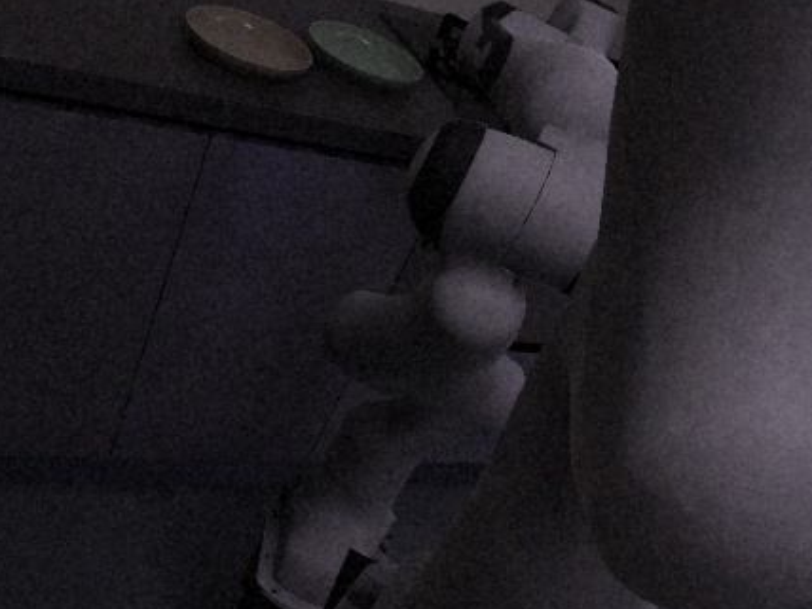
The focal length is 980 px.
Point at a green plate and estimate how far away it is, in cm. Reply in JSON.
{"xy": [384, 63], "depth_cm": 164.8}
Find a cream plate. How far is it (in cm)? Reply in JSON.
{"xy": [283, 54], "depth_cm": 151.8}
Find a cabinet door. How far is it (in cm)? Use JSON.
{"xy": [334, 217], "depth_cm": 153.6}
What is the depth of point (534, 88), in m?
0.88
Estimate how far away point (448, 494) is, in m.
2.22
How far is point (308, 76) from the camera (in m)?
1.50
